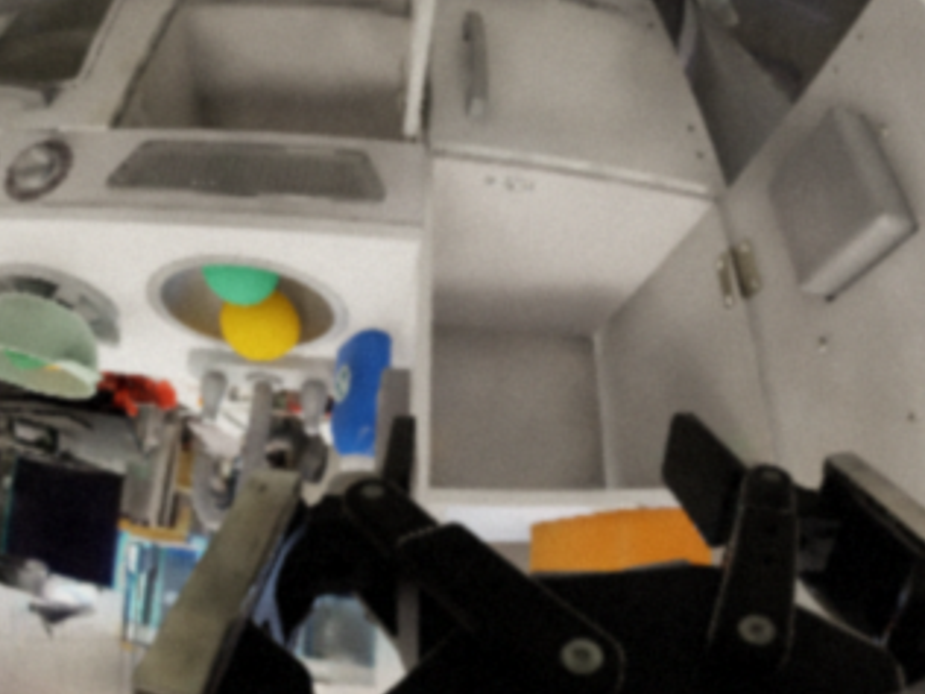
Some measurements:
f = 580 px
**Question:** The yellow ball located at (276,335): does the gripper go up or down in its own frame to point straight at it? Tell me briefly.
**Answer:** You'd move down.

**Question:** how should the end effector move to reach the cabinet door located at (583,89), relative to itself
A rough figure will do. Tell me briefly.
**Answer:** That's 4 inches right, 6 inches up and 13 inches forward.

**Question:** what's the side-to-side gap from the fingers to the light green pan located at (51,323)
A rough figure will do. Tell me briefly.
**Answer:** About 12 inches left.

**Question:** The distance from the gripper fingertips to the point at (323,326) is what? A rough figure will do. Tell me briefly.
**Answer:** Approximately 13 inches.

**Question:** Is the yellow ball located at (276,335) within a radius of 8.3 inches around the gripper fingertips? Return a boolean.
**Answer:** False

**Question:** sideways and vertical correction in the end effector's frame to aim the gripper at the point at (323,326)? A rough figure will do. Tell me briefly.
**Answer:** You'd move 5 inches left and 2 inches down.

